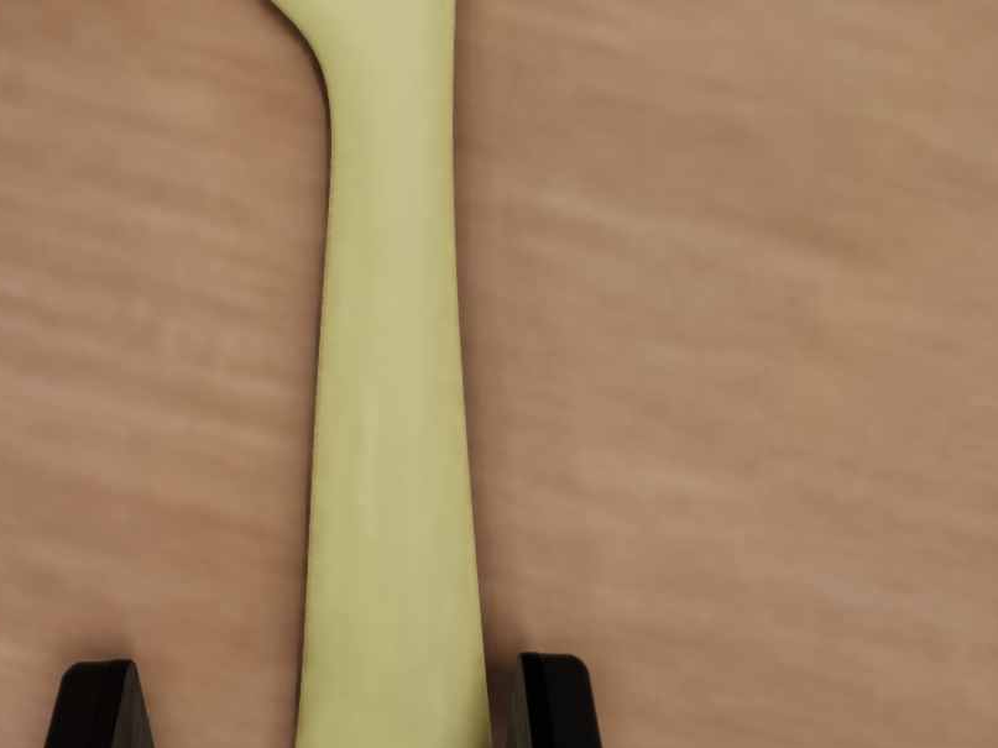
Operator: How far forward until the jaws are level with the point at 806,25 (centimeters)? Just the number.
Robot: 3.8
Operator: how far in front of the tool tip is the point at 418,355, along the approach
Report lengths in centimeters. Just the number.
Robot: 1.8
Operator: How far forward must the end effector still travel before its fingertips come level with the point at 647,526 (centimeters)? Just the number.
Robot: 1.4
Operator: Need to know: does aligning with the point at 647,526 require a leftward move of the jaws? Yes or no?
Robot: no
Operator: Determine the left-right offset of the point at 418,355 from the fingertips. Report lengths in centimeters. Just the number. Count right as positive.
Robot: 0.9
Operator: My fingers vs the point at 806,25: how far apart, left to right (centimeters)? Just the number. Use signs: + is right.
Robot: 4.6
